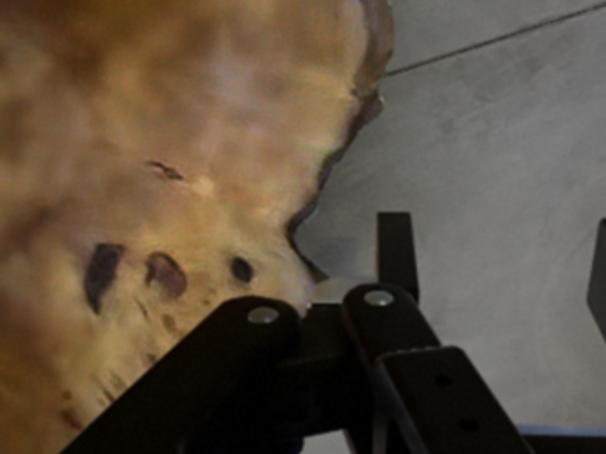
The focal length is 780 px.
* **offset from gripper axis to point (x=177, y=113):** 0.081 m left / 0.017 m up
* **camera-to-point (x=177, y=113) distance:** 0.210 m
* **L/R of point (x=44, y=204) w.r.t. gripper:** left
* **fingers to point (x=44, y=204) forward along the gripper's pointing direction:** 0.055 m
